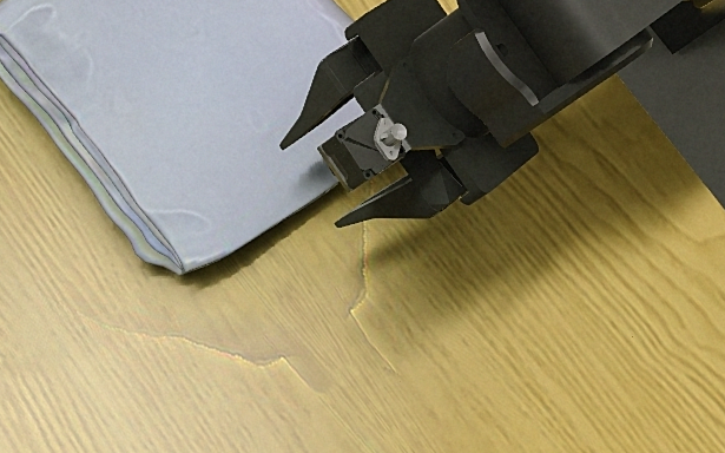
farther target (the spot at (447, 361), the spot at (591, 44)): The spot at (447, 361)
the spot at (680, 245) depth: 1.2 m
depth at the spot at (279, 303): 1.2 m
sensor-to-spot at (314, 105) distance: 1.1 m
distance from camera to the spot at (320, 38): 1.2 m
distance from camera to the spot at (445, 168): 1.1 m
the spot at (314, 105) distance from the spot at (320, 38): 0.1 m
